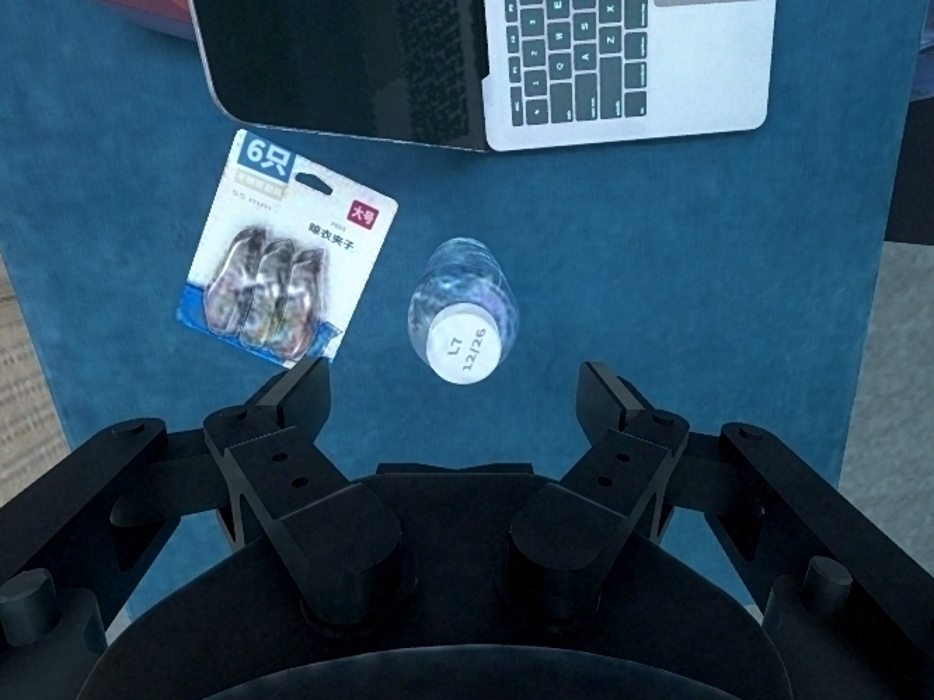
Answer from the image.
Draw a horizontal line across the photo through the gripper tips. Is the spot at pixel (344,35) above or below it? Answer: Above
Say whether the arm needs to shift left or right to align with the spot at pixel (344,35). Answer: left
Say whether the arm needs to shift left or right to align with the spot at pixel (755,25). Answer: right
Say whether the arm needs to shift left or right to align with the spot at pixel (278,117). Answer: left
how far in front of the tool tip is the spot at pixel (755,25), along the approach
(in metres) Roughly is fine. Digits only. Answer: 0.19
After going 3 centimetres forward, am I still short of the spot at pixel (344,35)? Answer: Yes
